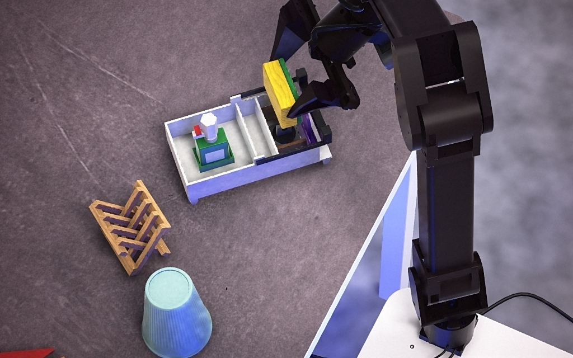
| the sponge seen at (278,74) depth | 1.80 metres. |
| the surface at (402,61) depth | 1.45 metres. |
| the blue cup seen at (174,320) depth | 1.70 metres. |
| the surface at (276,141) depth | 1.88 metres. |
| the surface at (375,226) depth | 1.86 metres. |
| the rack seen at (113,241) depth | 1.77 metres. |
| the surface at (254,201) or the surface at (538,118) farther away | The surface at (538,118). |
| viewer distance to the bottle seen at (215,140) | 1.84 metres. |
